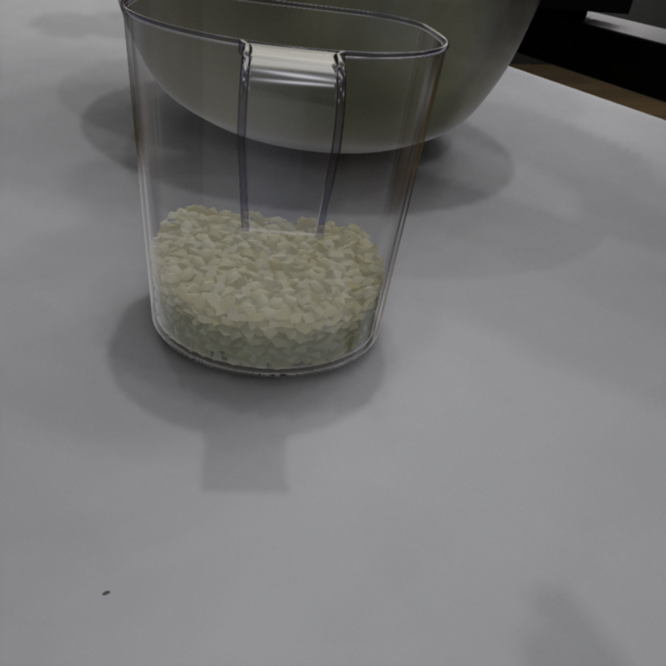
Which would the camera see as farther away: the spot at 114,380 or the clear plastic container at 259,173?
the spot at 114,380

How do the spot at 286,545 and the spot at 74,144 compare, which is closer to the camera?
the spot at 286,545

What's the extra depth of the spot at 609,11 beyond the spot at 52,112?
roughly 15.4 inches

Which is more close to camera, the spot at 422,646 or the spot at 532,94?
the spot at 422,646

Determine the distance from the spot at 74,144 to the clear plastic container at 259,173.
roughly 8.3 inches

